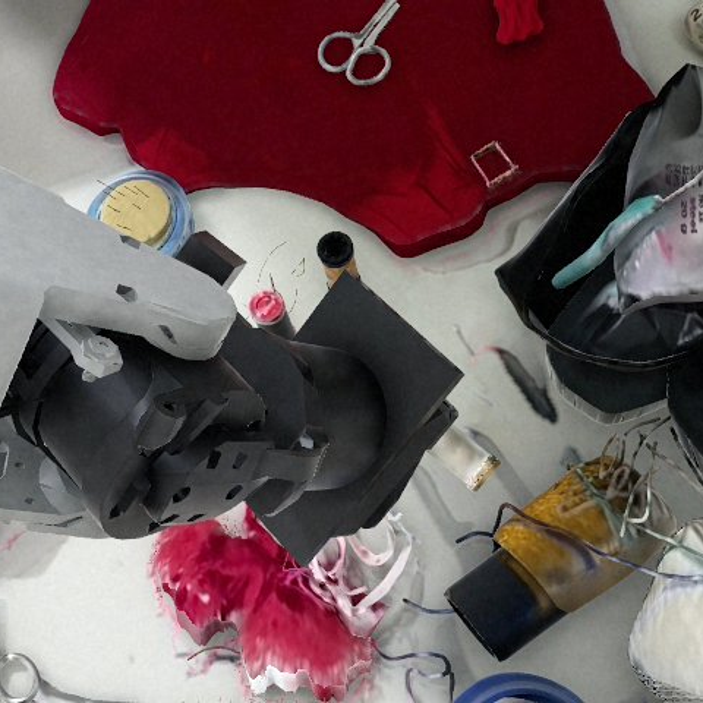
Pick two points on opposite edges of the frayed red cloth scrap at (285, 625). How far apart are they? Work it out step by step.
Actual size ≈ 12.9 cm
Endpoints: (159, 535), (358, 677)
Size in the image = √((358 - 159)² + (677 - 535)²) = 244 px
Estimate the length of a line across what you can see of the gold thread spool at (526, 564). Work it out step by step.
Actual size ≈ 5.1 cm
Endpoints: (499, 526), (564, 616)
Size in the image = √((564 - 499)² + (616 - 526)²) = 111 px
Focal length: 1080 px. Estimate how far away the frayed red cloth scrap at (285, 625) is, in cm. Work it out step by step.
Distance = focal length × actual size / size in the image = 1080 × 12.9 / 244 = 57.1 cm
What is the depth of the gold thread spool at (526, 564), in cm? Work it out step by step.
Distance = focal length × actual size / size in the image = 1080 × 5.1 / 111 = 49.6 cm
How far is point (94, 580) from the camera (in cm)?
59.9
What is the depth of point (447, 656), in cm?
55.1
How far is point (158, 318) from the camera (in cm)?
30.0
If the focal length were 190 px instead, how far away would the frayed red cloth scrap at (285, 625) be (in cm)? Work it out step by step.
Distance = focal length × actual size / size in the image = 190 × 12.9 / 244 = 10.0 cm
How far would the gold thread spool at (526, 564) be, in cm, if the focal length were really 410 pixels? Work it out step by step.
Distance = focal length × actual size / size in the image = 410 × 5.1 / 111 = 18.8 cm
